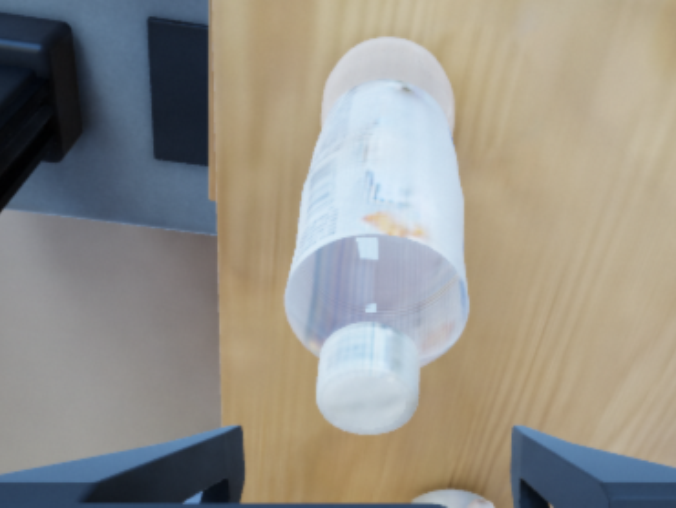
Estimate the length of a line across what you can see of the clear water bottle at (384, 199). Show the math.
Actual span ≈ 5.9 cm
Edge pixels: (301, 192), (464, 207)
Span in the image = √((464 − 301)² + (207 − 192)²) = 164 px
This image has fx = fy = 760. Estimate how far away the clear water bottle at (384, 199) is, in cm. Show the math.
Distance = focal length × actual span ÷ span in the image = 760 × 5.9 ÷ 164 = 27.3 cm
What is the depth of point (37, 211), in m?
1.097
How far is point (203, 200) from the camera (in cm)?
108.1
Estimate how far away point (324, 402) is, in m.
0.211
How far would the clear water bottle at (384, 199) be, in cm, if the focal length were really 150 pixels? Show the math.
Distance = focal length × actual span ÷ span in the image = 150 × 5.9 ÷ 164 = 5.4 cm
